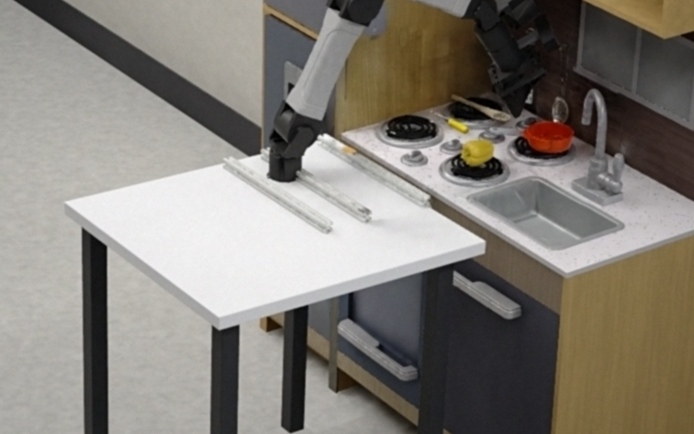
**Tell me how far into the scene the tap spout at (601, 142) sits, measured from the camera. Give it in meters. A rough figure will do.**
4.2

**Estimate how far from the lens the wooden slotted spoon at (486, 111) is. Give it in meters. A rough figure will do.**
4.5

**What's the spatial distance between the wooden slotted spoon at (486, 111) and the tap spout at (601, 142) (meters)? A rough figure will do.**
0.4

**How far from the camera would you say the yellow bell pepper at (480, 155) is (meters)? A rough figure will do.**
4.2

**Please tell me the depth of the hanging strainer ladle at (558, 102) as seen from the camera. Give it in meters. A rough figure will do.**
4.4

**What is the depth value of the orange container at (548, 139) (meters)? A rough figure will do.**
4.4

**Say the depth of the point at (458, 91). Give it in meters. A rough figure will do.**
4.6

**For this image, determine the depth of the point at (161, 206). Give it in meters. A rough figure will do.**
4.0

